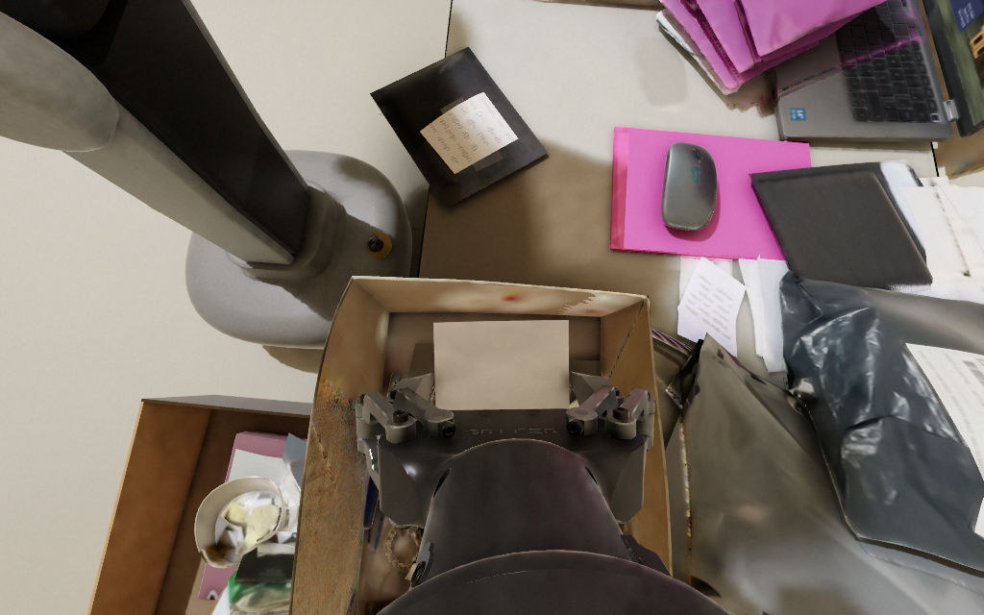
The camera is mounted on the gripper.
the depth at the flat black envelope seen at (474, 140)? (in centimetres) 38.3 centimetres
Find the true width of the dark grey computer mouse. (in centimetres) 5.6 centimetres
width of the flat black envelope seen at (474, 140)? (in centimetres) 13.8 centimetres
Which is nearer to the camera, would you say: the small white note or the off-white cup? the small white note
